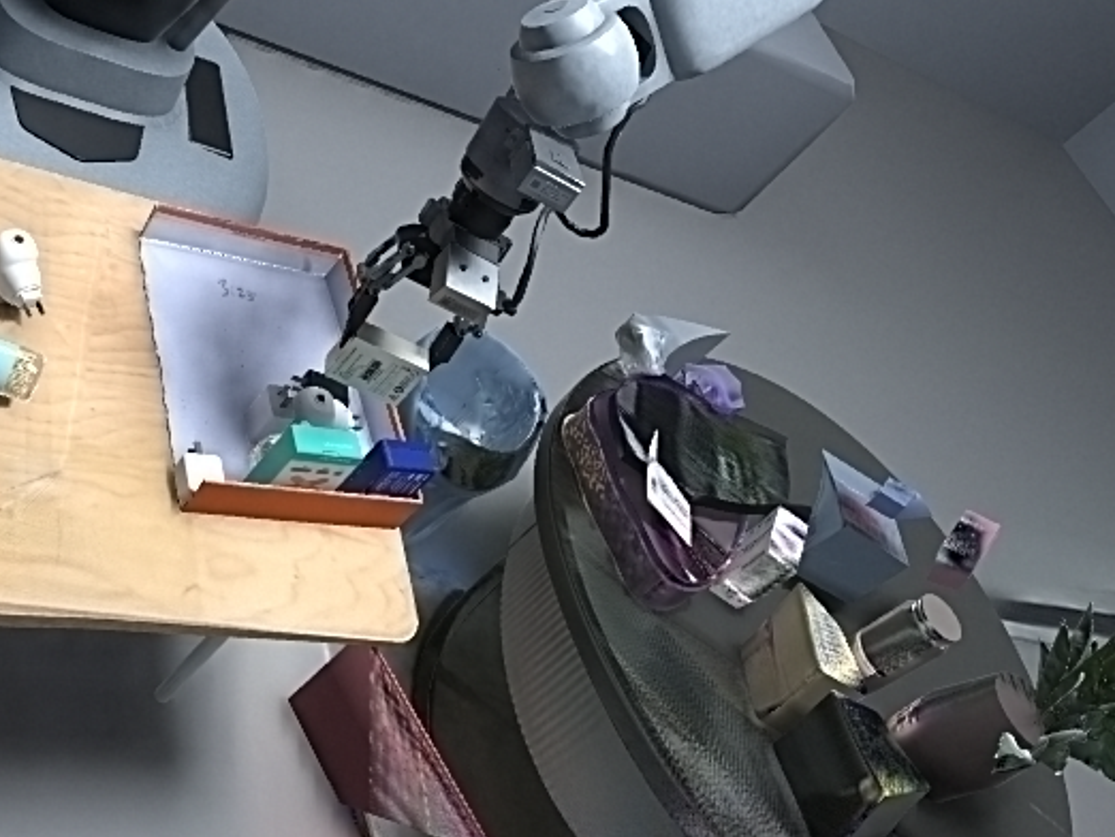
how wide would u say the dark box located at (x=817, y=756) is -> 103 mm
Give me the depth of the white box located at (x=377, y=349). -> 1026 mm
